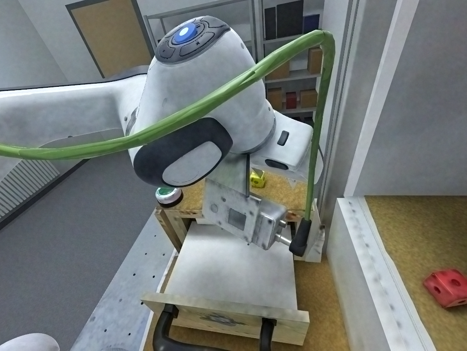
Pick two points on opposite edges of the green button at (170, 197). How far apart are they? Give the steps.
Real size: about 6.8 cm
Endpoints: (156, 197), (183, 197)
Apparent size = 183 - 156 = 27 px
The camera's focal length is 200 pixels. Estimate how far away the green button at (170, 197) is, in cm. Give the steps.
Depth = focal length * real size / apparent size = 200 * 6.8 / 27 = 50.4 cm
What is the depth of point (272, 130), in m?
0.26
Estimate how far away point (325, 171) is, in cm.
46.8
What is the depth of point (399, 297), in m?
0.29
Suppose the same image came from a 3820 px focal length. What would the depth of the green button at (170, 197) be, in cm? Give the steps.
Depth = focal length * real size / apparent size = 3820 * 6.8 / 27 = 962.1 cm
